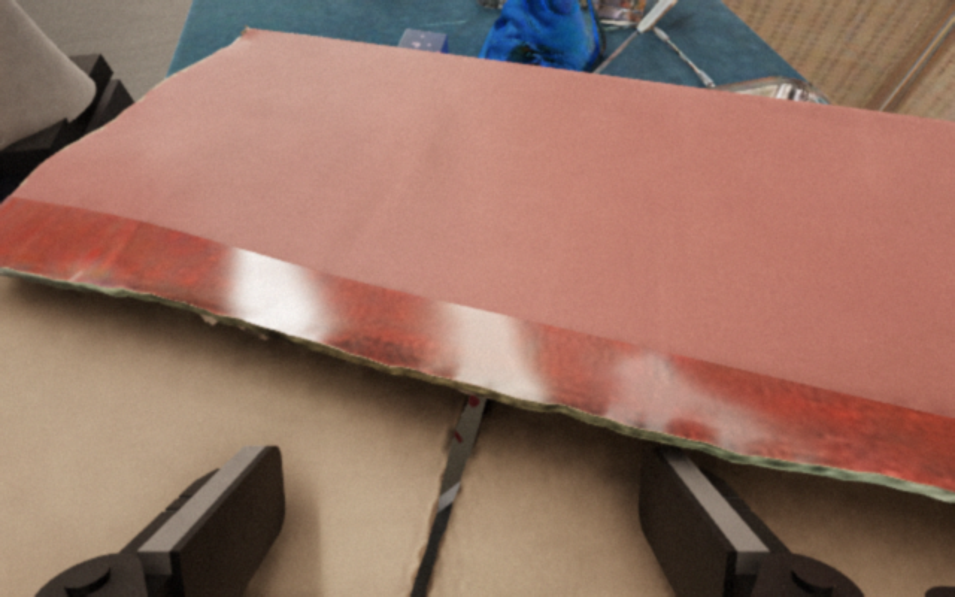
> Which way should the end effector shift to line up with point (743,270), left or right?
Right.
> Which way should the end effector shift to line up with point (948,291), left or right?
Right.
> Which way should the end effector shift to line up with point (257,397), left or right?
Left.
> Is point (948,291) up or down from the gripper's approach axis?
Up.
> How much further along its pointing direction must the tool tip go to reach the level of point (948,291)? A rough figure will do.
Roughly 1 cm.
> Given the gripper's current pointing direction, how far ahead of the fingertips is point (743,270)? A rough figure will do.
Roughly 2 cm.
